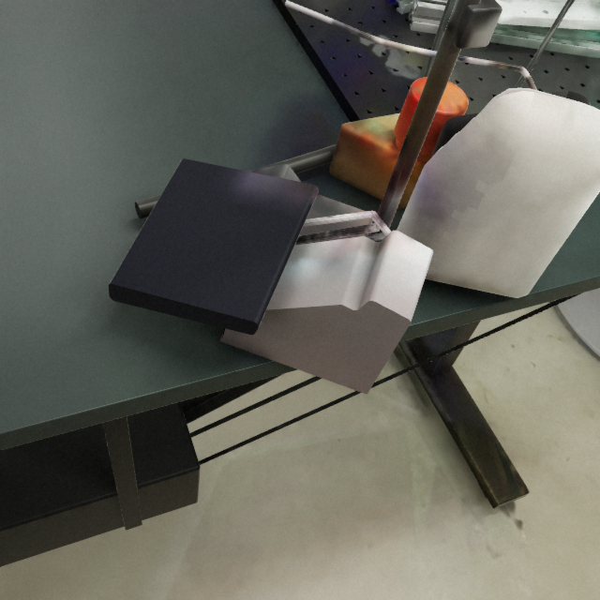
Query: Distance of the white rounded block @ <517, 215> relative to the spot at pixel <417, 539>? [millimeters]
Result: 920mm
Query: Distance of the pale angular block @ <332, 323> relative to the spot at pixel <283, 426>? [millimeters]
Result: 413mm
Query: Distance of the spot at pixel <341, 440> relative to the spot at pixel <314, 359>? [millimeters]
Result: 907mm
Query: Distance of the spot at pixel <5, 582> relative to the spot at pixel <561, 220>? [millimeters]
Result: 1015mm
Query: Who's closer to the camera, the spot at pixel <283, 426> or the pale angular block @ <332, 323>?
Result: the pale angular block @ <332, 323>
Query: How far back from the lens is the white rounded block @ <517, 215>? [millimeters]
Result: 366mm
